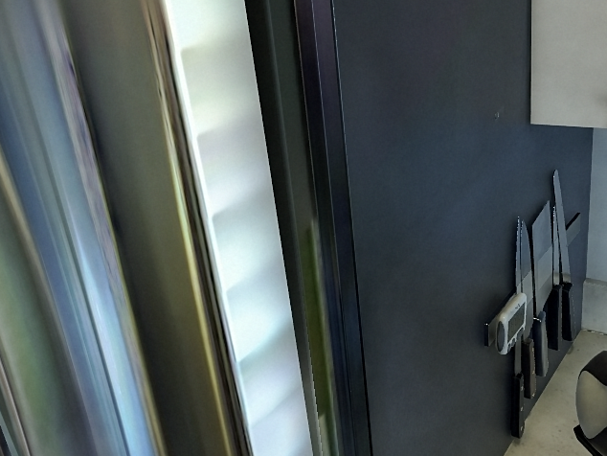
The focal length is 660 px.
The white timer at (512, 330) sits 87.9 cm from the camera.
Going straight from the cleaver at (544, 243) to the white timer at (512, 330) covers 18.4 cm.
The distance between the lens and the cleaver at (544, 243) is 99.5 cm.
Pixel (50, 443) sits 77.6 cm from the camera.
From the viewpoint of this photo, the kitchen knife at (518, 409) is 99.5 cm away.
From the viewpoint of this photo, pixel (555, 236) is 103.9 cm away.
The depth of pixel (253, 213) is 51.9 cm.
